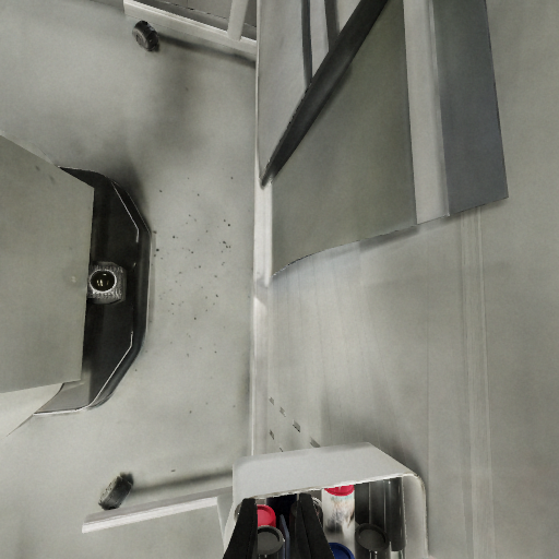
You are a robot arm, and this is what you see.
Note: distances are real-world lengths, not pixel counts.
range the spot at pixel (x=23, y=360) to the spot at pixel (x=171, y=95) = 782 mm.
est. distance the spot at pixel (x=507, y=58) to the spot at pixel (x=99, y=7) = 1137 mm.
measured depth of the spot at pixel (x=171, y=95) = 827 mm.
